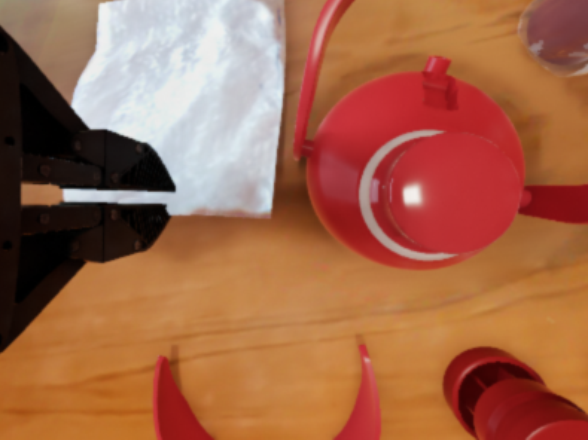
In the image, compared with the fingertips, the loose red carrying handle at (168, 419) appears lower.
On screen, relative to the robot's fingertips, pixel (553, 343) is lower.
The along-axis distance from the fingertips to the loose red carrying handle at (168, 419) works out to 2 cm.
